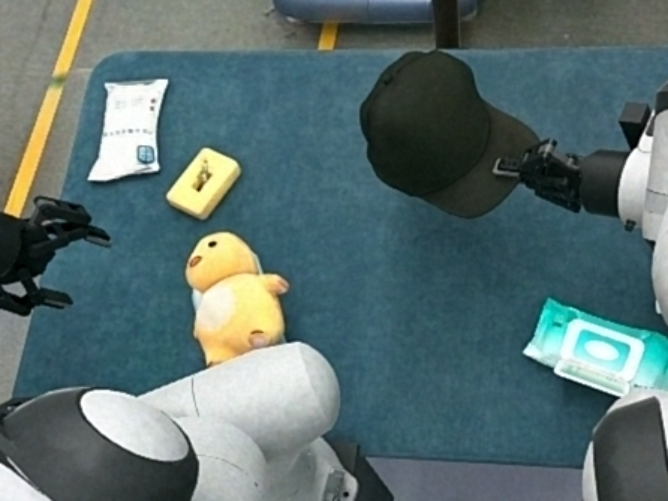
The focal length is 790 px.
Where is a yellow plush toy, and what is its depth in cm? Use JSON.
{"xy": [228, 282], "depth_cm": 109.2}
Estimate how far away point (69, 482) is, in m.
0.406
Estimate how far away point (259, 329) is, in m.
1.060
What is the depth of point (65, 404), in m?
0.432
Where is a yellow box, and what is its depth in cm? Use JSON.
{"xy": [202, 198], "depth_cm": 127.7}
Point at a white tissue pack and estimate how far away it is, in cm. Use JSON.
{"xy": [123, 108], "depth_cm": 136.0}
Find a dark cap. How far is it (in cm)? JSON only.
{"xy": [447, 113], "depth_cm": 95.0}
